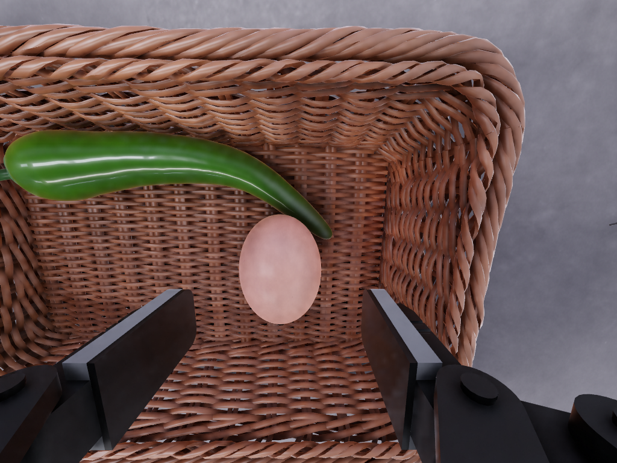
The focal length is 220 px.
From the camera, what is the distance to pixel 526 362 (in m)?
0.174

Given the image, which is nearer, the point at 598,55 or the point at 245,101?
the point at 245,101

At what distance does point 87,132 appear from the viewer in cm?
10.6

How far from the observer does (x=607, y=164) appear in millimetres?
146

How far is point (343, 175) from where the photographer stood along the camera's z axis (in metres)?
0.135

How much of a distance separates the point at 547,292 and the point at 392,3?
0.220 metres

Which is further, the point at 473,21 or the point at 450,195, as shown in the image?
the point at 473,21

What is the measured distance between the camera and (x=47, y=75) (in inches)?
3.10

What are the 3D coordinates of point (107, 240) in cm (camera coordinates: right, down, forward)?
(-12.8, 0.6, 14.1)

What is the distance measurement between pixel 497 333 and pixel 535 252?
0.066m

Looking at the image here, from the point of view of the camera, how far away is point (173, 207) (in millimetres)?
138

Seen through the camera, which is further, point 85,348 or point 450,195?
point 450,195

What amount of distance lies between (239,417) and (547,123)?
0.257 metres

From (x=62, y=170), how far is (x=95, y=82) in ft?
0.146

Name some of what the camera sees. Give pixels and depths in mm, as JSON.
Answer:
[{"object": "pinkish brown egg", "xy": [296, 266], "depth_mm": 101}, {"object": "green chili pepper", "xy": [52, 157], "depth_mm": 98}]

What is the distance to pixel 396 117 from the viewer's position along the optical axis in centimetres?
10.5

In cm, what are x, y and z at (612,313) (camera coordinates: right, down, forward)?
(22.9, 6.2, 16.7)

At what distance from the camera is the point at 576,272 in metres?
0.160
